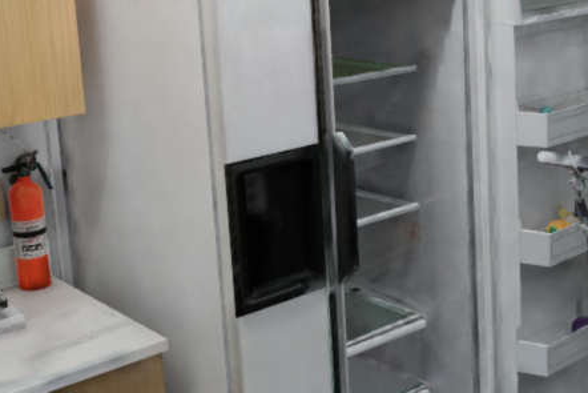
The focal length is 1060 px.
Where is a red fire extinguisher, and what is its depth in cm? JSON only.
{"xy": [31, 193], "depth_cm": 274.7}
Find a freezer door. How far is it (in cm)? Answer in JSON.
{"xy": [281, 300], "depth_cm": 248.4}
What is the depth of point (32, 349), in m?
2.44
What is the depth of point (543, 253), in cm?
290.5
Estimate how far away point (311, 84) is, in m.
2.47
